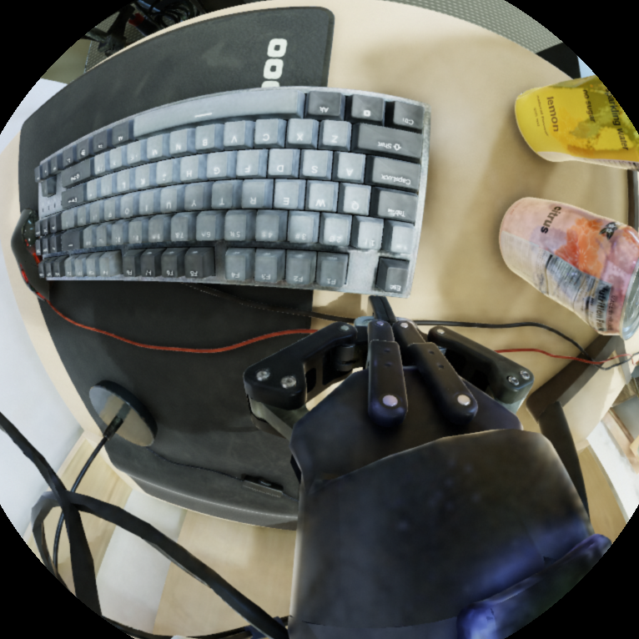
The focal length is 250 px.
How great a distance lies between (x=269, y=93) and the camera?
0.100m

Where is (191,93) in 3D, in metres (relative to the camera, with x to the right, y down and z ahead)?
(-0.093, -0.164, 0.115)

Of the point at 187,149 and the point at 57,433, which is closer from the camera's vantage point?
the point at 187,149

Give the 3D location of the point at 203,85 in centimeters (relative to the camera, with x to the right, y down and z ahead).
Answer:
(-8.2, -16.7, 11.3)

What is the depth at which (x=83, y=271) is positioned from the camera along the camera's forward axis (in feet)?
0.472

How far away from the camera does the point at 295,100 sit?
103 mm

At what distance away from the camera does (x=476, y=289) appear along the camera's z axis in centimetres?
18.3

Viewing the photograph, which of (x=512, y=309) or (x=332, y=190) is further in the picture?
(x=512, y=309)

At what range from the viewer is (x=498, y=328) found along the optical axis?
0.192m

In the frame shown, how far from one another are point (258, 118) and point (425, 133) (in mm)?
100

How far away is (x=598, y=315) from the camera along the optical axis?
2.87 inches

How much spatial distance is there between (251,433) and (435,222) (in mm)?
288

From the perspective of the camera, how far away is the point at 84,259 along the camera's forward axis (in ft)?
0.468

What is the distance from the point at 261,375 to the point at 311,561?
0.062m

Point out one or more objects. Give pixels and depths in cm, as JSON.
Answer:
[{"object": "lamp cord switch", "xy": [254, 485], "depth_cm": 31.0}, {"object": "black cable", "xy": [267, 307], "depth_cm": 19.2}, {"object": "pink soda can", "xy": [591, 274], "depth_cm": 7.6}, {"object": "black desk lamp", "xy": [110, 410], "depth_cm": 25.8}, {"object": "red mouse cable", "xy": [206, 350], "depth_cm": 21.1}]

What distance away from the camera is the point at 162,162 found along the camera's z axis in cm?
11.7

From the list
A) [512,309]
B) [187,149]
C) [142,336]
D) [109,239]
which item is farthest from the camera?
[142,336]

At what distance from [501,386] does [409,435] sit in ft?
0.164
